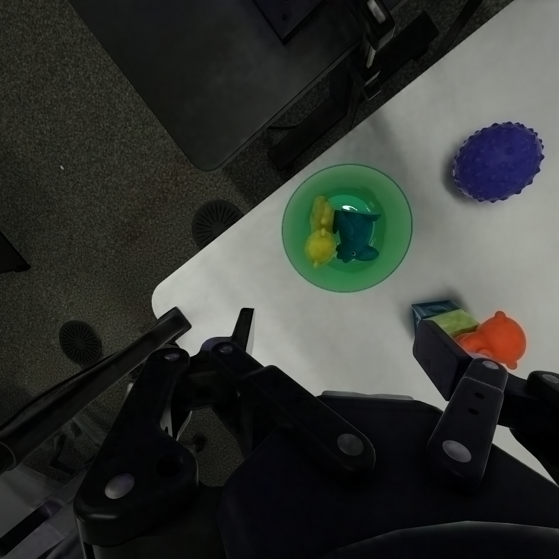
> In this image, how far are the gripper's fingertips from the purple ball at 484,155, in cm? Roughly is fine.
Approx. 29 centimeters.
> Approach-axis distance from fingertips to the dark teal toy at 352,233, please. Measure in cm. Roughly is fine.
Approx. 22 centimeters.
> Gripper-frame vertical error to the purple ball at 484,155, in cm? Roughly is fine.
Up 10 centimeters.
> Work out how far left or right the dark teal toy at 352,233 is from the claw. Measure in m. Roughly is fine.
Right 0.06 meters.
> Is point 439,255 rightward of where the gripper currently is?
Yep.
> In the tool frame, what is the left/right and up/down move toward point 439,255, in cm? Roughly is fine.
Right 19 centimeters, then down 3 centimeters.
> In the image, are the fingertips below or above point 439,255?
Below.
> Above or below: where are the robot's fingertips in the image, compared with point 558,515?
Above.
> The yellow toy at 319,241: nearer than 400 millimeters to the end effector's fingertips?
Yep.
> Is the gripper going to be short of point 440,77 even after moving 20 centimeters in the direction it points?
Yep.
